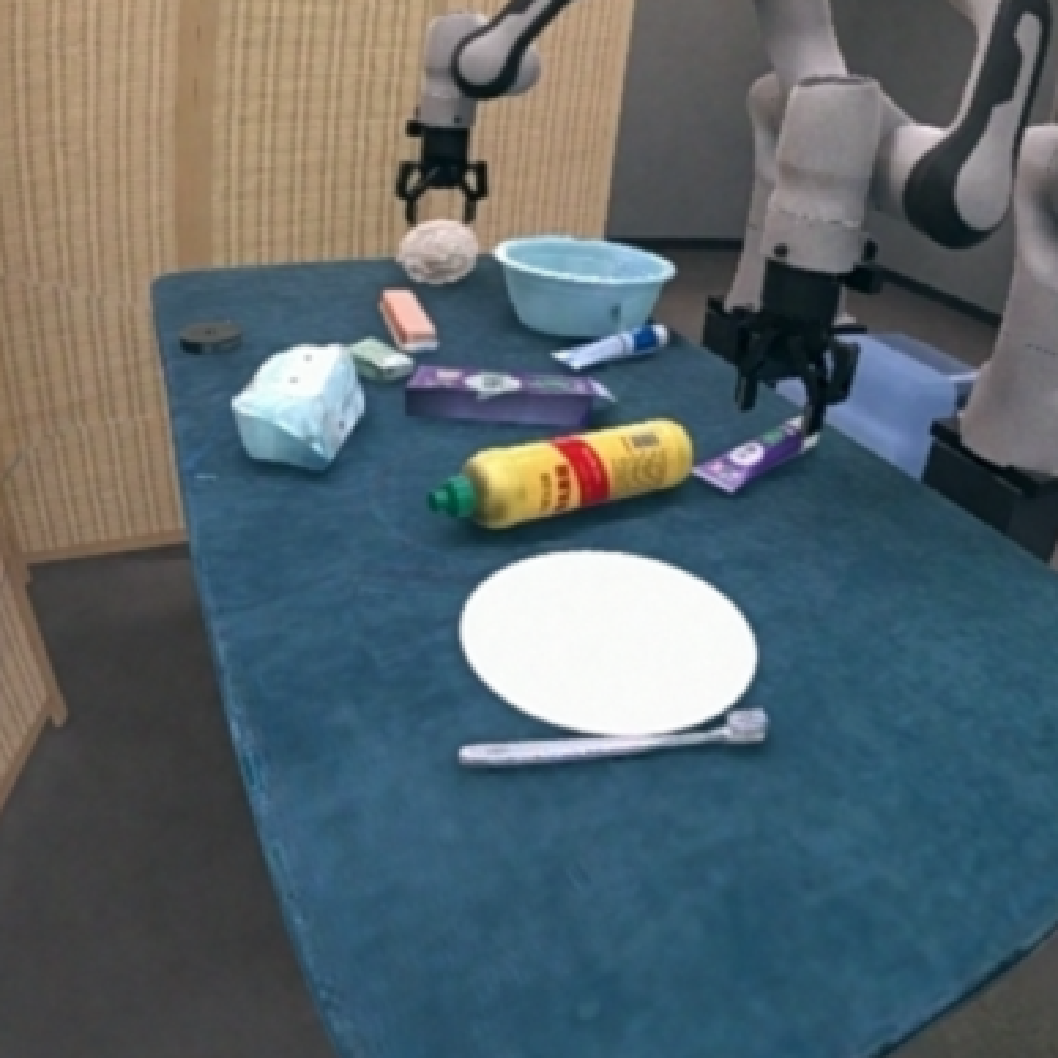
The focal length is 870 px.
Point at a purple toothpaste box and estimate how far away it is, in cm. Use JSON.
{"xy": [520, 403], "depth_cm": 87.8}
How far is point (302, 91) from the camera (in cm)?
153.0
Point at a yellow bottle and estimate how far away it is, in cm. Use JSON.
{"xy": [556, 477], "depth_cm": 69.1}
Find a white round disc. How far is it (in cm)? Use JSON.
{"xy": [591, 630], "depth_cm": 58.8}
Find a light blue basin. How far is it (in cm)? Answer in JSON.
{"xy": [548, 304], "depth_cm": 112.2}
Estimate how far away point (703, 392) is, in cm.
104.0
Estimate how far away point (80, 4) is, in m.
1.189
